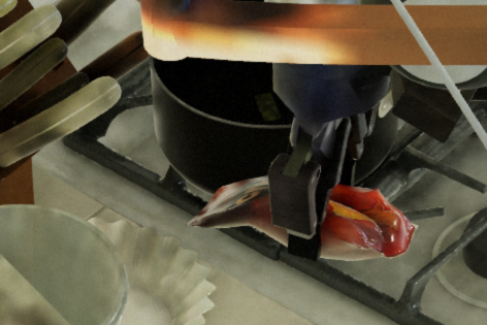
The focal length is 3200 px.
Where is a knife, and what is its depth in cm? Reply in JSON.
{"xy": [49, 24], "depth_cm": 209.0}
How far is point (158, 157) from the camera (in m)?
2.508
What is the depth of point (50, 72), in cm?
223.4
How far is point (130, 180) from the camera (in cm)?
244.4
